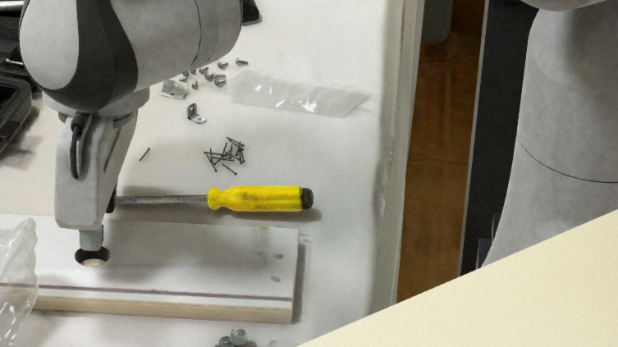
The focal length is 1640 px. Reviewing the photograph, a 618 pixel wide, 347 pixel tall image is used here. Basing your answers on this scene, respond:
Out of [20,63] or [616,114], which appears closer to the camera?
[616,114]

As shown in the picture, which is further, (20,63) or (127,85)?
(20,63)

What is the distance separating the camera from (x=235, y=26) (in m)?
1.243

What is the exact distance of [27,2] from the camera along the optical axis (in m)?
1.177

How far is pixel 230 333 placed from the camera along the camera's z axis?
1302 millimetres

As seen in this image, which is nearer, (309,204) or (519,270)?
(519,270)

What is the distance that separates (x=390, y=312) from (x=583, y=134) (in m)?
0.456

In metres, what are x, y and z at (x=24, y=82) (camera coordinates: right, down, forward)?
(-0.275, -0.088, 1.580)

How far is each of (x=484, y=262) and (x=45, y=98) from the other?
0.381m

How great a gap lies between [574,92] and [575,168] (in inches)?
2.26

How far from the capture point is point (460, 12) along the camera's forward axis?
2997 mm

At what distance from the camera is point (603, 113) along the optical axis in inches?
41.77

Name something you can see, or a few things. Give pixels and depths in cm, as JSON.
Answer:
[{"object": "small clear bag", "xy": [294, 93], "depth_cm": 161.1}, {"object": "long yellow handled screwdriver", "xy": [264, 200], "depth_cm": 144.7}]

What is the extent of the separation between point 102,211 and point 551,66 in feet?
1.333

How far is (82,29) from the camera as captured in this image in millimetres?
1144

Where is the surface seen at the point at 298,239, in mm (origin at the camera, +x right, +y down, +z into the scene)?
(-9, 57, 1408)

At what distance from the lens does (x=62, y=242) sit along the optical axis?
1.395 meters

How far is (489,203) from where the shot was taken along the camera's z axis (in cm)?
175.4
